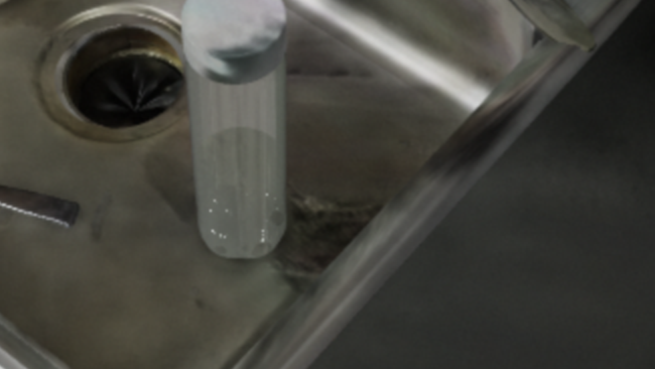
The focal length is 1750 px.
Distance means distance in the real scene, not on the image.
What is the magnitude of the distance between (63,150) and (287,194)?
154 mm

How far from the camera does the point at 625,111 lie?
3.357 feet

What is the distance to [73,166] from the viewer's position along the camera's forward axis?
1151 mm

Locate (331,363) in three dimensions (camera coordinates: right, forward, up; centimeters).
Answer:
(0.2, 93.0, -9.5)

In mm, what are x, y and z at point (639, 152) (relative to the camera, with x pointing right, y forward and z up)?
(178, 1008, 18)

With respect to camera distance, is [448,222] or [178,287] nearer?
[448,222]

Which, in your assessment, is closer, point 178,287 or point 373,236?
point 373,236

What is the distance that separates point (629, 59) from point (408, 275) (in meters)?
0.200

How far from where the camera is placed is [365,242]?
3.172 ft

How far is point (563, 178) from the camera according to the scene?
3.272ft

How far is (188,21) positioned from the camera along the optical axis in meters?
0.945

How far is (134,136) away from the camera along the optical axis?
1172 mm

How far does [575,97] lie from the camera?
3.374ft

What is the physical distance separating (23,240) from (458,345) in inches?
12.63

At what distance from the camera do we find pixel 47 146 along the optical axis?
116.0cm

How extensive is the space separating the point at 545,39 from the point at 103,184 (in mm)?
303
